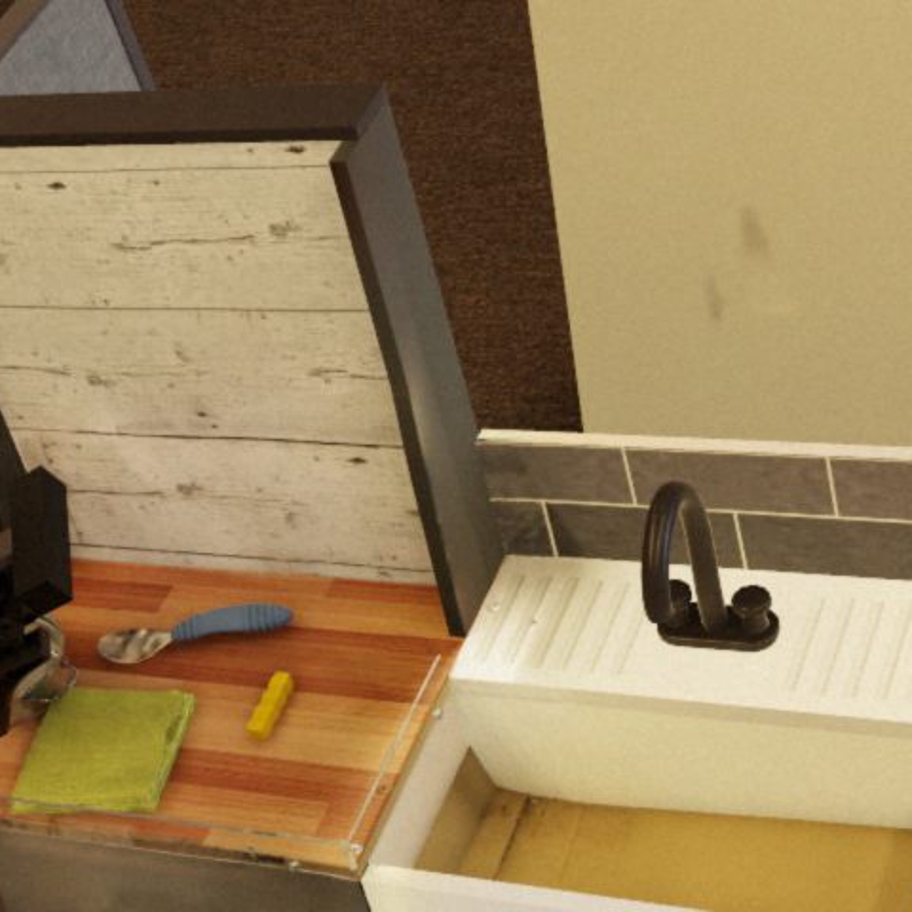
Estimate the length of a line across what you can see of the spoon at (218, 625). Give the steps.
True size ≈ 13.2 cm
Edge pixels: (100, 653), (289, 609)
Apparent size = sqrt((289 - 100)^2 + (653 - 609)^2) = 194 px
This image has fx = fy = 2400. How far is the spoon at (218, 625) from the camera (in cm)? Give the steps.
Distance = focal length * true size / apparent size = 2400 * 13.2 / 194 = 163.3 cm
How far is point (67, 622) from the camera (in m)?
1.667
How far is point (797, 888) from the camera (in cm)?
142.1
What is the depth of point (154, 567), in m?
1.687
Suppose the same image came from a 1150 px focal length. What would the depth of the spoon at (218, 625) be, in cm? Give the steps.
Distance = focal length * true size / apparent size = 1150 * 13.2 / 194 = 78.2 cm
